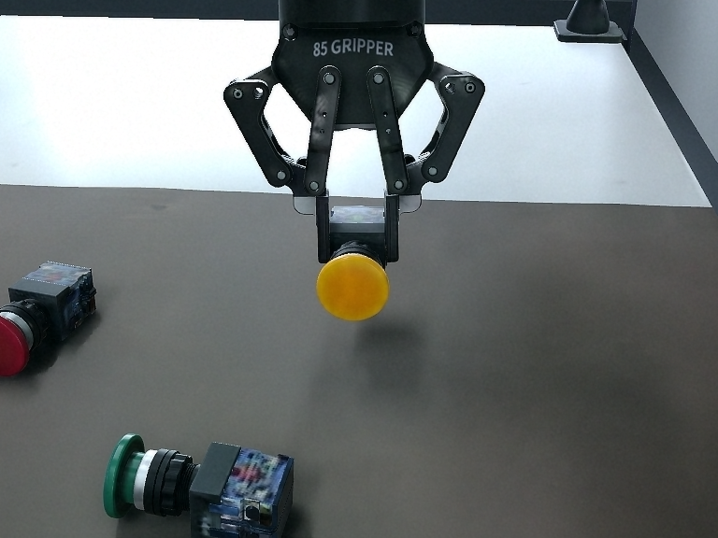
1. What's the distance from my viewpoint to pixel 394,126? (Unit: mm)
Roughly 489 mm.
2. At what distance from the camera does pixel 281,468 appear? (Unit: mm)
Looks like 418 mm.
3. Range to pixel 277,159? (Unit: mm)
I'd say 496 mm.
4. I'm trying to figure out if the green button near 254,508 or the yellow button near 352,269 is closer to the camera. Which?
It's the green button.
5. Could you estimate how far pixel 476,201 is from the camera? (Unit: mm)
I'd estimate 712 mm.
